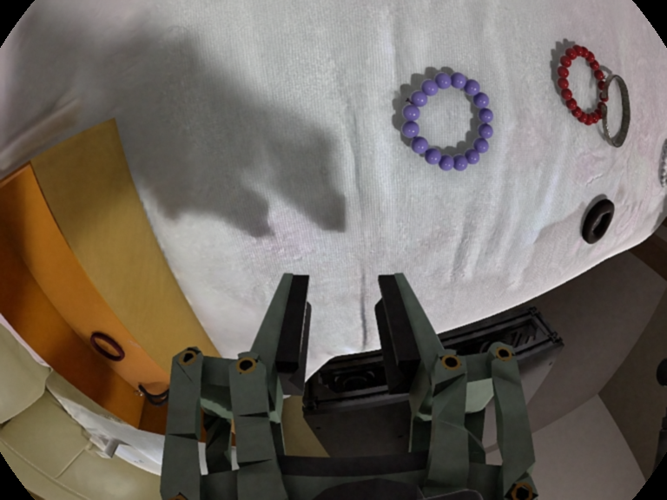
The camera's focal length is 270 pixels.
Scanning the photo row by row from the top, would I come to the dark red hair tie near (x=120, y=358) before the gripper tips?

no

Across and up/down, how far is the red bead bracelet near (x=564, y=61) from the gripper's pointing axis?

5.8 in to the right, 5.6 in up

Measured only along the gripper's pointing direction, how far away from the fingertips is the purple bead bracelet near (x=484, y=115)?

1.6 in

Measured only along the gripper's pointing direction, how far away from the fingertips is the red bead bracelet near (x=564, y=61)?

1.8 in

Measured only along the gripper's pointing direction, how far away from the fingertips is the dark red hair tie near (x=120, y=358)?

1.4 in

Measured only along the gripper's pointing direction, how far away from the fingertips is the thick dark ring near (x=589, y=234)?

2.0 in

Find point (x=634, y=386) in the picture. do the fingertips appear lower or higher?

higher

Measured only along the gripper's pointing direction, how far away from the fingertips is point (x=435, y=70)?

2.0 in

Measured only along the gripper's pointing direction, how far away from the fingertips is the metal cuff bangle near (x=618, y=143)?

2.0 in

